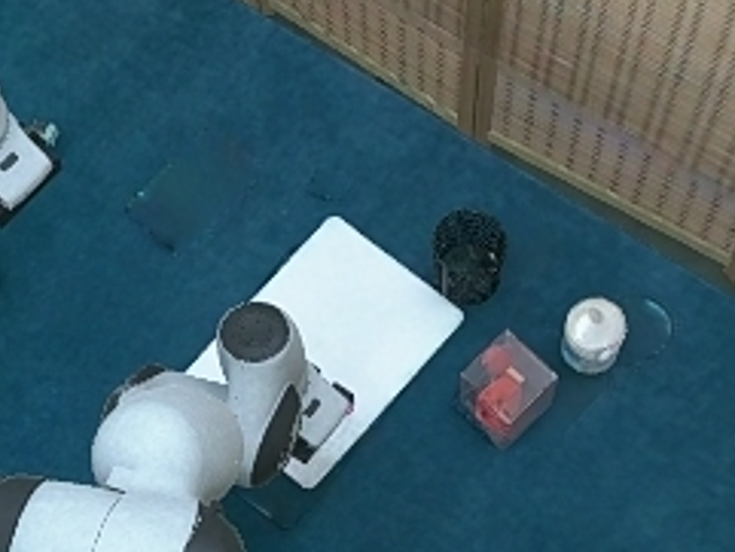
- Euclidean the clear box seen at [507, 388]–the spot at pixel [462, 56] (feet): 3
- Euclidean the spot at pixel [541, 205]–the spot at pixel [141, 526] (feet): 3
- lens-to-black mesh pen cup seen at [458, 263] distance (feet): 7
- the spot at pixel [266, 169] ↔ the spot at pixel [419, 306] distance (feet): 1
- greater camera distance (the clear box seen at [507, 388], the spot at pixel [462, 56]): spot at pixel [462, 56]
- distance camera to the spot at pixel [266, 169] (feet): 7
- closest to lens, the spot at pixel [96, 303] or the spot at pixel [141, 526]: spot at pixel [141, 526]
